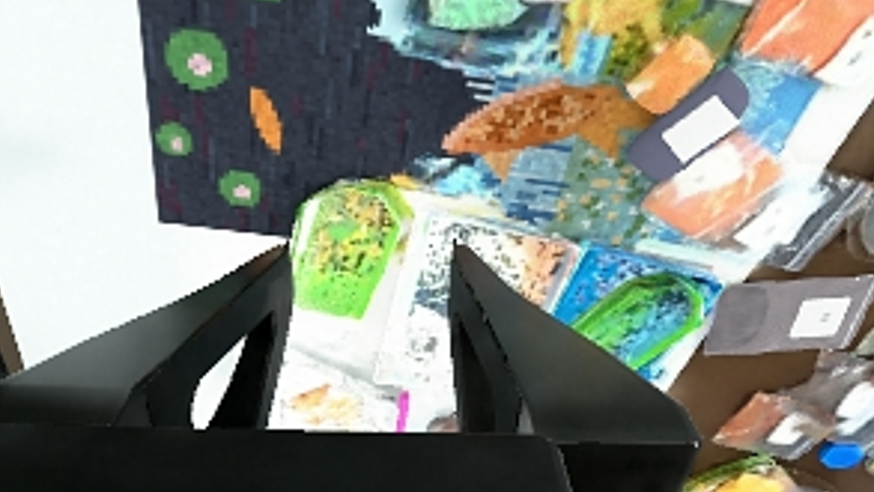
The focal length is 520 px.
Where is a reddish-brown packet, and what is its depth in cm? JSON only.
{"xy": [786, 433], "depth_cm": 33.0}
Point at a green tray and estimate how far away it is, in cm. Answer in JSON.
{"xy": [323, 269], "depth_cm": 27.3}
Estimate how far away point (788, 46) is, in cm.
21.2
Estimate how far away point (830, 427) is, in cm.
32.9
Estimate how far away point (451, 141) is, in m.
0.240
